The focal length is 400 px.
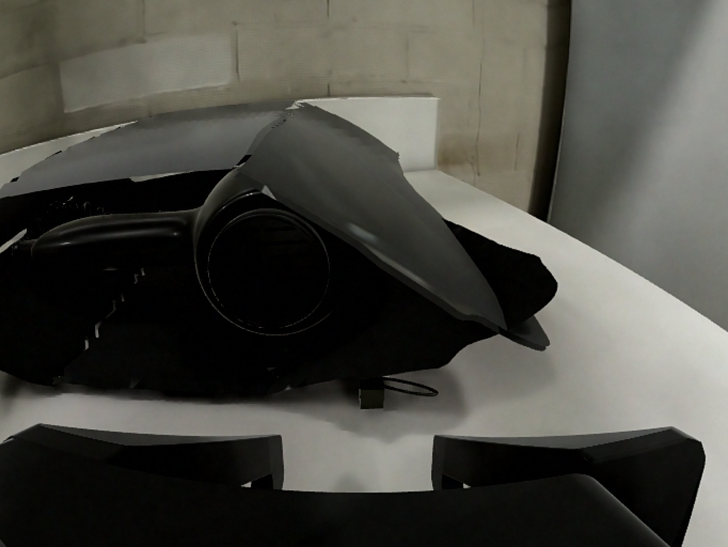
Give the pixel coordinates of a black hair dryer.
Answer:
[262, 283]

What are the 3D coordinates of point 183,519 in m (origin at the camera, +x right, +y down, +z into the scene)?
(-0.015, 0.021, 0.028)

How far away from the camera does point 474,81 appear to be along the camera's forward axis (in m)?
0.518

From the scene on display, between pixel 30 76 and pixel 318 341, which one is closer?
pixel 318 341

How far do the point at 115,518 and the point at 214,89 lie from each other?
463 mm

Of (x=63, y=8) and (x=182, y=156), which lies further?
(x=63, y=8)

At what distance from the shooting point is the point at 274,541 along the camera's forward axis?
27 mm

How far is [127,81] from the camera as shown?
354mm

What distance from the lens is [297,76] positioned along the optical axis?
430mm

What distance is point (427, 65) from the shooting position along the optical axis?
1.574 ft

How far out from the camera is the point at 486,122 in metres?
0.556

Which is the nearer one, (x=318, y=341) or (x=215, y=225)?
(x=215, y=225)

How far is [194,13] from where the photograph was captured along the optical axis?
1.146 feet

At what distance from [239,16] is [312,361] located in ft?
1.298

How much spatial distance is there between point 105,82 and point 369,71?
316 mm

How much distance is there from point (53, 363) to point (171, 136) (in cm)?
13.9

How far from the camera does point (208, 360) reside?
0.631 feet

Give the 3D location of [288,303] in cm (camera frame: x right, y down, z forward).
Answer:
(-2.9, 1.2, 15.2)
